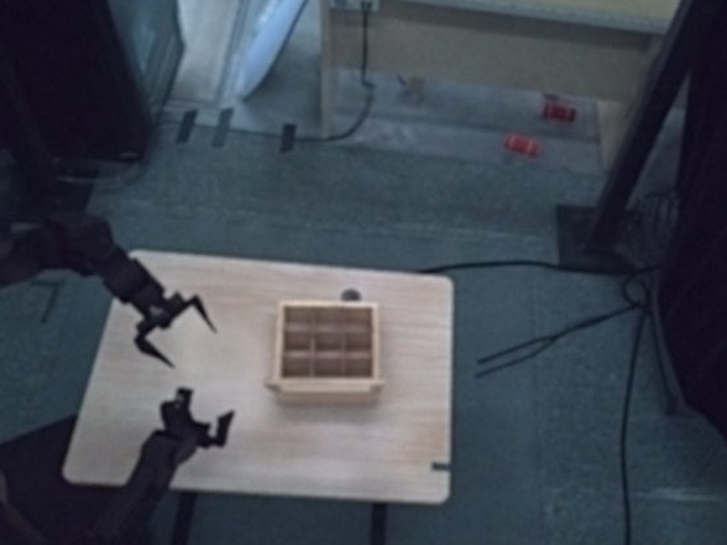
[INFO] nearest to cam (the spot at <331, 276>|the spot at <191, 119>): The spot at <331, 276>.
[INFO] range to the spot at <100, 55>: 2.67 meters.
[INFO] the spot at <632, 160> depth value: 2.59 meters.
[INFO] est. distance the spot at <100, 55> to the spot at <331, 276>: 1.20 meters.
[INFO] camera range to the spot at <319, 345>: 1.88 meters.
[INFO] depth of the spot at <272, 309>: 1.95 meters.
